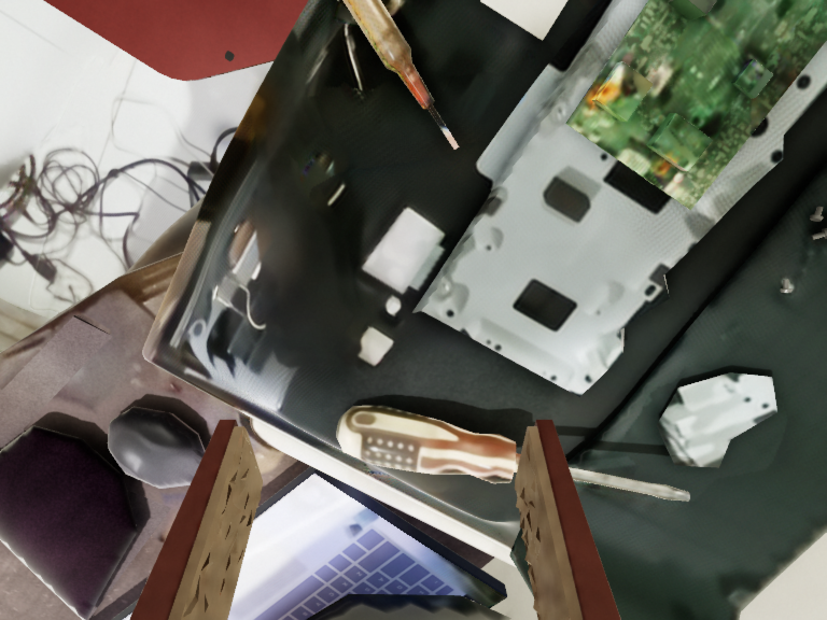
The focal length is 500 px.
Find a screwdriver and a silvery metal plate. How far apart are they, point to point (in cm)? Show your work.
Screwdriver: at (423, 450), depth: about 28.3 cm
Silvery metal plate: at (589, 247), depth: about 25.9 cm
Gap across the image: about 14.0 cm
Depth gap = 28.3 - 25.9 = 2.4 cm
Distance = sqrt(gap across the image^2 + depth gap^2) = sqrt(14.0^2 + 2.4^2) = 14.2 cm
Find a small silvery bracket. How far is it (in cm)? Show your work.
Position in the image: (743, 397)
Opposite edges: (662, 438), (776, 405)
Apparent size = sqrt((776 - 662)^2 + (438 - 405)^2) = 119 px
Actual size: about 6.6 cm
Depth = focal length * actual size / apparent size = 500 * 6.6 / 119 = 27.7 cm
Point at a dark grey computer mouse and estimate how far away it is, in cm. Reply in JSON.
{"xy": [149, 434], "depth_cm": 47.4}
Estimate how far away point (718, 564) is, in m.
0.341
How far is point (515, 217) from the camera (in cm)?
25.4
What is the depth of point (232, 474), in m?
0.101
